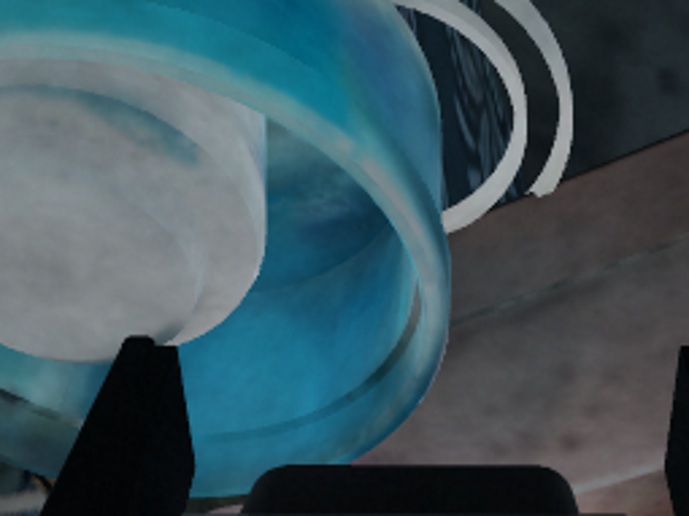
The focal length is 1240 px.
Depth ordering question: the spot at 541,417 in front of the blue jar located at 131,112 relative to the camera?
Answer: No
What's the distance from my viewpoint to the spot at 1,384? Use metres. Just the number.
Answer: 0.220
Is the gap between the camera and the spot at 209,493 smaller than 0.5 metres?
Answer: Yes
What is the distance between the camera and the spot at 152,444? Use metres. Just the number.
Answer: 0.155
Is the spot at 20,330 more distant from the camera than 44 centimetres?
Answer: No
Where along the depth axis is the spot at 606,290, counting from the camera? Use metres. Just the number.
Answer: 0.208
